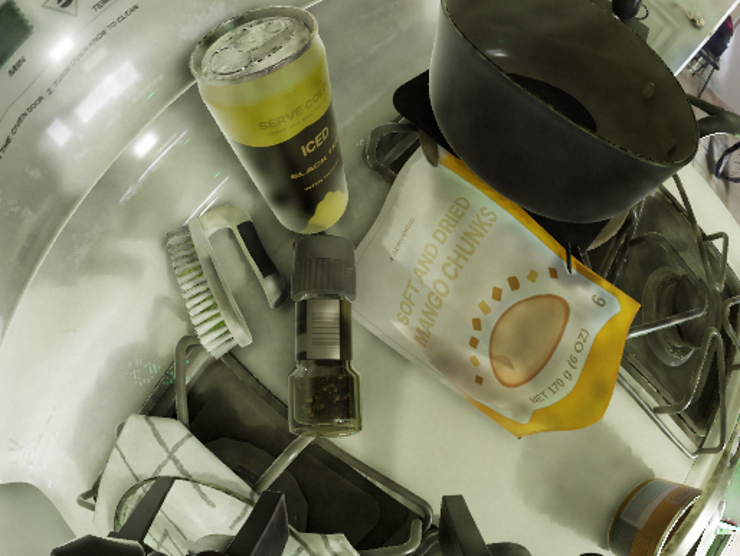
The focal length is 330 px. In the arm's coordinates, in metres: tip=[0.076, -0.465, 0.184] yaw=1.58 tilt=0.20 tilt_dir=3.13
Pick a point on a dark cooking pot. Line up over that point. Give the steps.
Dark cooking pot: pixel (507, 153)
Spot straight below the gripper: (370, 443)
Offset right in the picture ~ 0.064 m
Offset up in the picture ~ 0.147 m
Picture right, in the arm's axes = (cos(yaw), sin(yaw)) = (cos(1.58), sin(1.58)) = (-0.009, 1.000)
Picture up, in the arm's axes = (-sin(yaw), cos(yaw)) = (-1.000, -0.009)
Move = offset right * picture right + offset up * picture up = 0.064 * (-0.009, 1.000) + 0.147 * (-1.000, -0.009) = (-0.148, 0.063) m
Target = tip + move = (0.076, -0.465) + (-0.148, 0.063) = (-0.072, -0.402) m
Length of the move = sqrt((-0.148)**2 + 0.063**2) = 0.161 m
Lined up before moving (within 0.02 m)? 0.161 >= 0.02, so no
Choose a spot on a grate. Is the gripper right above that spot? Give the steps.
Grate: pixel (698, 365)
Spot straight below the gripper: (370, 443)
Offset right in the picture ~ 0.269 m
Offset up in the picture ~ 0.033 m
Picture right, in the arm's axes = (cos(yaw), sin(yaw)) = (cos(1.58), sin(1.58)) = (-0.009, 1.000)
Picture up, in the arm's axes = (-sin(yaw), cos(yaw)) = (-1.000, -0.009)
Move = offset right * picture right + offset up * picture up = 0.269 * (-0.009, 1.000) + 0.033 * (-1.000, -0.009) = (-0.035, 0.269) m
Target = tip + move = (0.076, -0.465) + (-0.035, 0.269) = (0.041, -0.196) m
Length of the move = sqrt((-0.035)**2 + 0.269**2) = 0.271 m
Lined up (within 0.02 m)? 0.271 >= 0.02, so no
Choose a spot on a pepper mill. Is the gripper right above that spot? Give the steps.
Pepper mill: pixel (321, 283)
Spot straight below the gripper: (370, 443)
Offset right in the picture ~ -0.028 m
Offset up in the picture ~ 0.099 m
Picture right, in the arm's axes = (cos(yaw), sin(yaw)) = (cos(1.58), sin(1.58)) = (-0.009, 1.000)
Picture up, in the arm's axes = (-sin(yaw), cos(yaw)) = (-1.000, -0.009)
Move = offset right * picture right + offset up * picture up = -0.028 * (-0.009, 1.000) + 0.099 * (-1.000, -0.009) = (-0.099, -0.029) m
Target = tip + move = (0.076, -0.465) + (-0.099, -0.029) = (-0.023, -0.494) m
Length of the move = sqrt((-0.099)**2 + (-0.029)**2) = 0.103 m
Lined up (within 0.02 m)? 0.103 >= 0.02, so no
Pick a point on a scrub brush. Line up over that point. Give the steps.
Scrub brush: pixel (219, 333)
Spot straight below the gripper: (370, 443)
Offset right in the picture ~ -0.093 m
Offset up in the picture ~ 0.069 m
Picture right, in the arm's axes = (cos(yaw), sin(yaw)) = (cos(1.58), sin(1.58)) = (-0.009, 1.000)
Picture up, in the arm's axes = (-sin(yaw), cos(yaw)) = (-1.000, -0.009)
Move = offset right * picture right + offset up * picture up = -0.093 * (-0.009, 1.000) + 0.069 * (-1.000, -0.009) = (-0.068, -0.094) m
Target = tip + move = (0.076, -0.465) + (-0.068, -0.094) = (0.008, -0.559) m
Length of the move = sqrt((-0.068)**2 + (-0.094)**2) = 0.116 m
Lined up before moving (within 0.02 m)? 0.116 >= 0.02, so no
